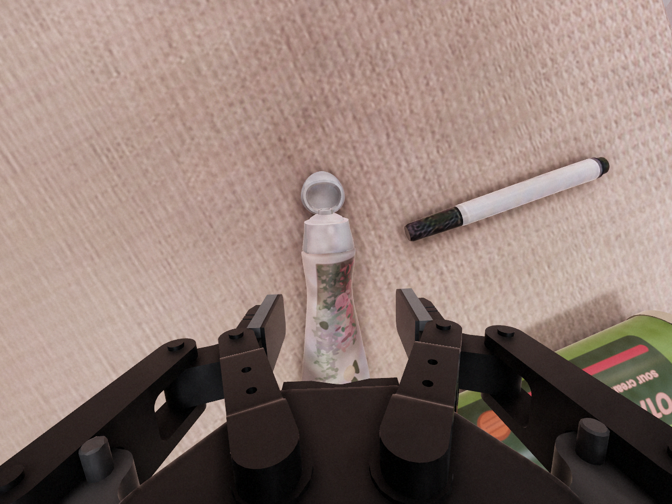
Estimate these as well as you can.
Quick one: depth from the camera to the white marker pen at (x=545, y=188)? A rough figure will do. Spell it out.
Twenty-two centimetres
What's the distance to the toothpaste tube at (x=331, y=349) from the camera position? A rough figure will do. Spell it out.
Twenty-one centimetres
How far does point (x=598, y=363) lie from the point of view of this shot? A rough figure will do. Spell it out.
Twenty centimetres
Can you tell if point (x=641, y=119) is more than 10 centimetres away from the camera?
Yes
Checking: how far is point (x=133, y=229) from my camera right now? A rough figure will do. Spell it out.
Twenty-two centimetres
